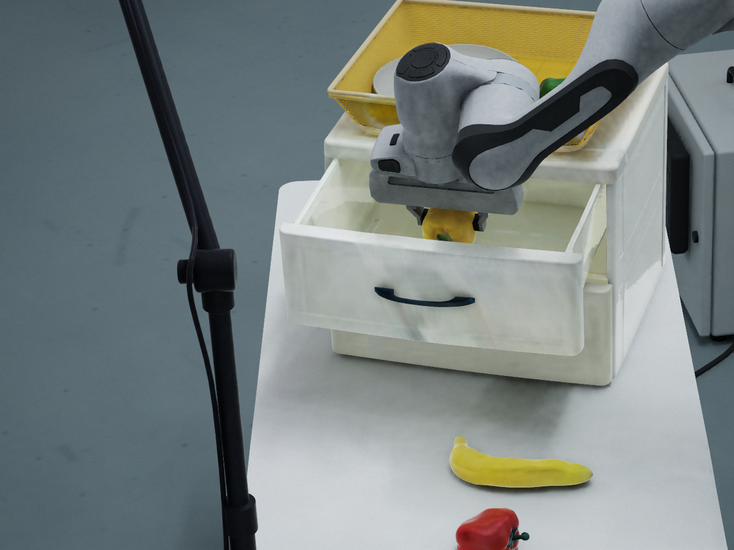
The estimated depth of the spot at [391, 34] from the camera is 3.3 meters.
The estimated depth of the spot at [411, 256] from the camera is 2.9 meters.
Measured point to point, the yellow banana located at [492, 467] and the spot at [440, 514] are 0.1 meters apart.
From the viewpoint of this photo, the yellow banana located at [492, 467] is 2.9 meters away.
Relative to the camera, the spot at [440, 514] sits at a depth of 2.9 meters.
